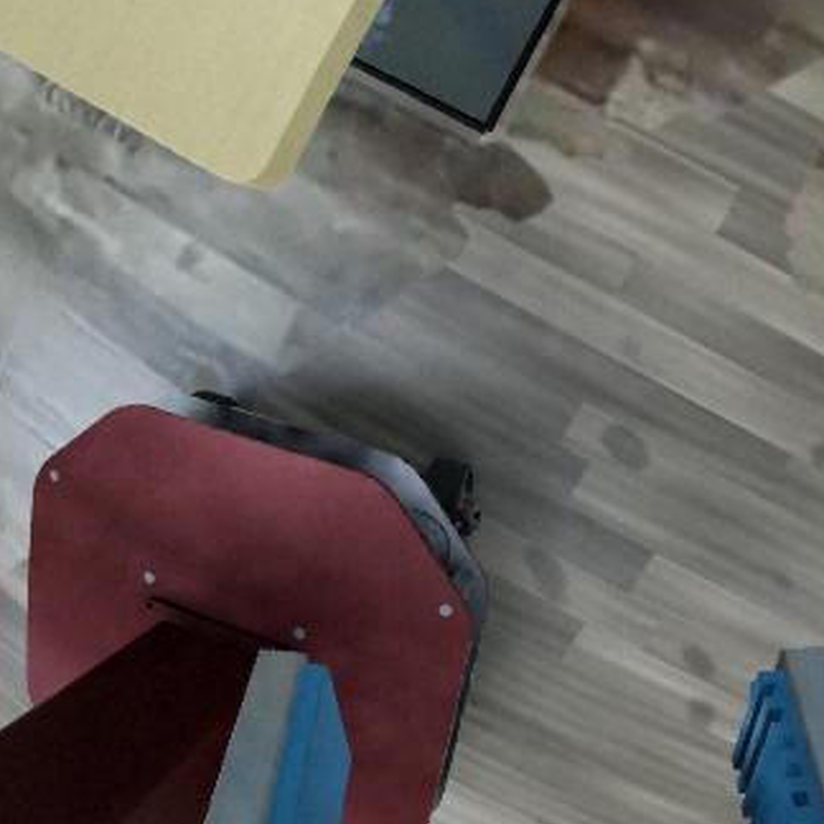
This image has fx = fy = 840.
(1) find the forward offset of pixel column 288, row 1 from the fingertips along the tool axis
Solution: About 26.5 cm.
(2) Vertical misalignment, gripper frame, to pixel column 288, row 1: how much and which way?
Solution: Up 6.1 cm.
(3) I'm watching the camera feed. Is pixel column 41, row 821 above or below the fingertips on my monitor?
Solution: Below.
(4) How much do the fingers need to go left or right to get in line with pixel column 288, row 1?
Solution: Left 9.5 cm.
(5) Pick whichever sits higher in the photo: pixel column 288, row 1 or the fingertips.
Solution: Pixel column 288, row 1.
